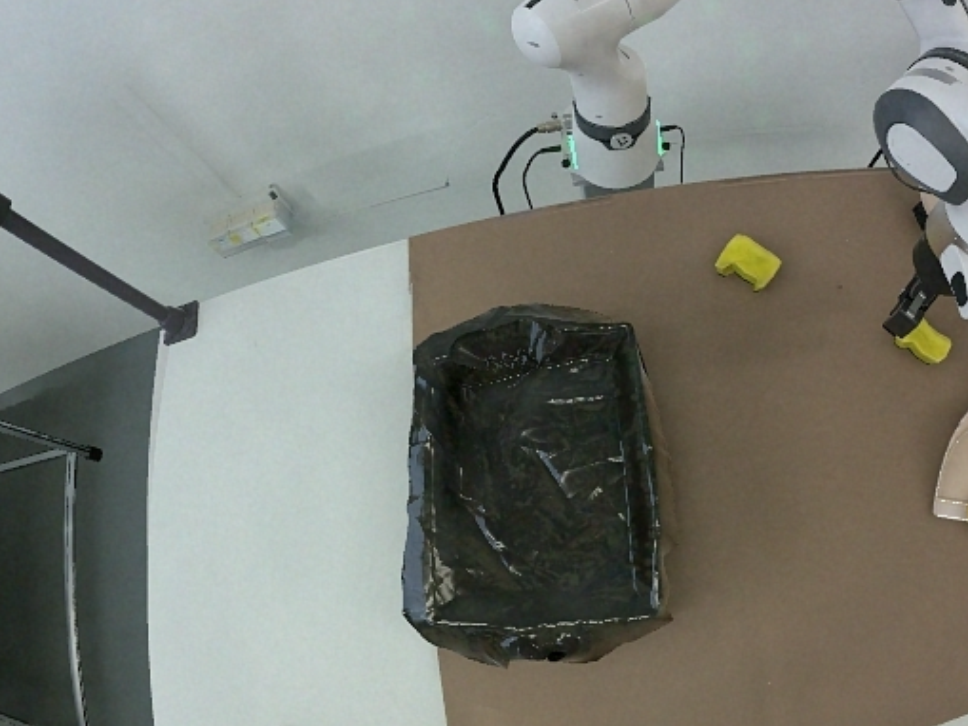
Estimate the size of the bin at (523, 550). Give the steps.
Actual size ≈ 39.1 cm
Edges: (534, 661), (553, 304)
Size in pixels = √((553 − 534)² + (661 − 304)²) = 358 px
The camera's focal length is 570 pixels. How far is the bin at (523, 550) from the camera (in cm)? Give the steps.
Depth = focal length × actual size ÷ size in pixels = 570 × 39.1 ÷ 358 = 62.3 cm
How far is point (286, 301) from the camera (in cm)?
83.3
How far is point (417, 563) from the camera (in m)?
0.582
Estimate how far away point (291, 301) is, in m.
0.830
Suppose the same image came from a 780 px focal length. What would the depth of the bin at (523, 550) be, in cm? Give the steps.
Depth = focal length × actual size ÷ size in pixels = 780 × 39.1 ÷ 358 = 85.2 cm
